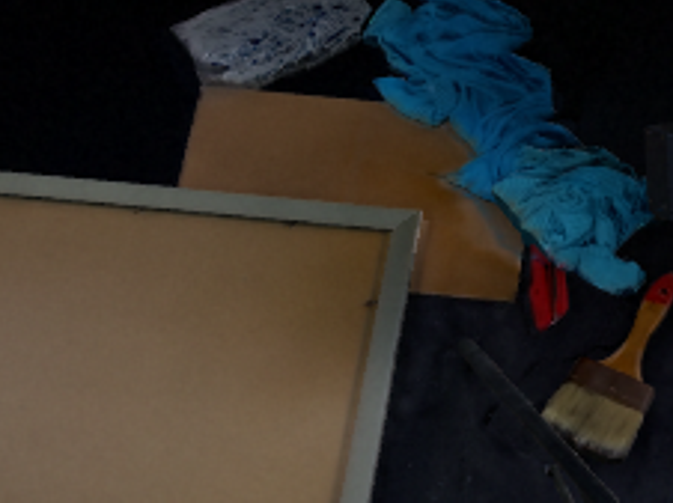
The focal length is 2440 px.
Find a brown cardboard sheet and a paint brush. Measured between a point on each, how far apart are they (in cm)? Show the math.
Brown cardboard sheet: pixel (326, 171), depth ≈ 227.1 cm
Paint brush: pixel (600, 430), depth ≈ 204.8 cm
Gap across the image ≈ 31.7 cm
Depth gap = 227.1 − 204.8 = 22.3 cm
Distance = √(gap across the image² + depth gap²) = √(31.7² + 22.3²) = 38.8 cm
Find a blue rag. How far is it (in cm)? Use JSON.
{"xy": [480, 61], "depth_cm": 235.3}
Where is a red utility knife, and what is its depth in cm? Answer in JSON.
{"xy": [546, 314], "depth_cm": 214.9}
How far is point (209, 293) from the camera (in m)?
2.16
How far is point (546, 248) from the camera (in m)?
2.19
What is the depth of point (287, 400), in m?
2.08
